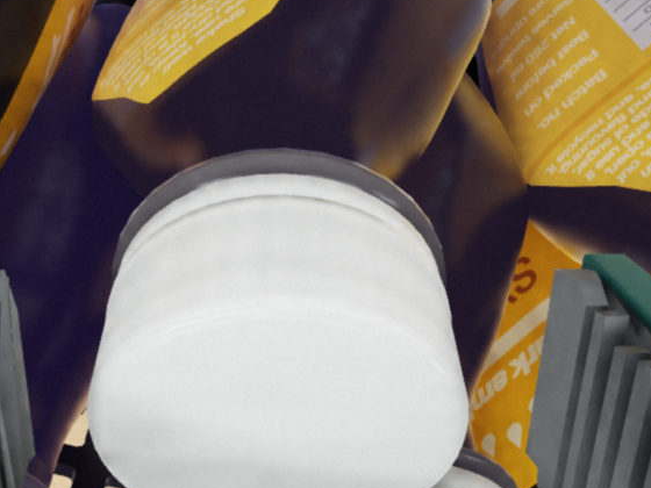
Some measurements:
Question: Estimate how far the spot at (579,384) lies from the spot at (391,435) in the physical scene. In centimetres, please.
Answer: I'd say 1.8 centimeters.

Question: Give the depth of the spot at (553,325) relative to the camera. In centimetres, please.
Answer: I'd estimate 7.4 centimeters.

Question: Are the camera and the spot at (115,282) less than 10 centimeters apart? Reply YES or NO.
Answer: YES.

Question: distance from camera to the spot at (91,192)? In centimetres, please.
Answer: Roughly 13.5 centimeters.

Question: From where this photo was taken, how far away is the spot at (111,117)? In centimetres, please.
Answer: 12.0 centimeters from the camera.

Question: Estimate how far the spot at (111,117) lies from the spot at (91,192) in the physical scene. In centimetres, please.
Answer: Somewhere around 2.1 centimeters.

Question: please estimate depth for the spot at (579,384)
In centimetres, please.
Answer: Close to 6.9 centimeters.

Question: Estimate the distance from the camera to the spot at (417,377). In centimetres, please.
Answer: About 6.3 centimeters.

